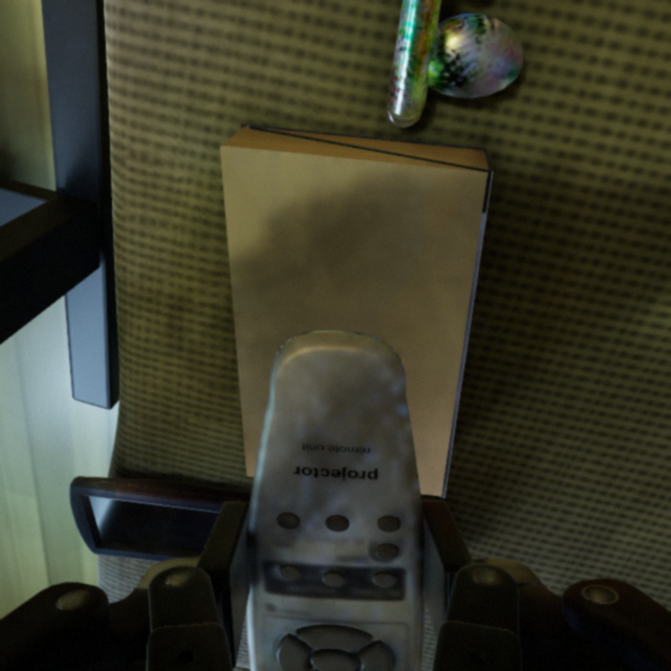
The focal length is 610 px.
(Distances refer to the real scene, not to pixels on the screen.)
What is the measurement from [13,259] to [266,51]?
472 mm

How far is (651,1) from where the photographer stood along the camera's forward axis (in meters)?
0.222

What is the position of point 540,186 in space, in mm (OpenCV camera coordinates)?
(89, -65, 264)

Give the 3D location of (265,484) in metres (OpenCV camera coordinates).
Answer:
(-0.016, 0.035, 0.142)

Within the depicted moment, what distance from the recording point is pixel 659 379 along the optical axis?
0.308 meters

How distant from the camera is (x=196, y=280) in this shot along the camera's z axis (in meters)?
0.305

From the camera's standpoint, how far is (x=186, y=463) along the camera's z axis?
373 mm

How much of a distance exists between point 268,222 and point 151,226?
7.8 centimetres

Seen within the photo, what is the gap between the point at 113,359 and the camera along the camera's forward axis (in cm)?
88.2

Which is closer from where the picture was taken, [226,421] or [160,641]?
[160,641]

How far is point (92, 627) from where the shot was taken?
4.12 inches

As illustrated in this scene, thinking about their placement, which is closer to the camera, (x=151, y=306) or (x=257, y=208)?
(x=257, y=208)

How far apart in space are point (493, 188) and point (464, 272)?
4.7cm

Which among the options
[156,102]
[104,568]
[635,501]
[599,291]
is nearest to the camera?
[156,102]

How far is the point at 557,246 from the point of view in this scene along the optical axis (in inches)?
10.92

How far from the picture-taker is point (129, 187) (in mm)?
287

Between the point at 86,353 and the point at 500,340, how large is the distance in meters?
0.718

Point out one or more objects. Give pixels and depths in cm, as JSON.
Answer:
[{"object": "projector remote", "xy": [338, 546], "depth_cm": 14.7}, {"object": "small green toy", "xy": [430, 58], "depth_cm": 21.6}]
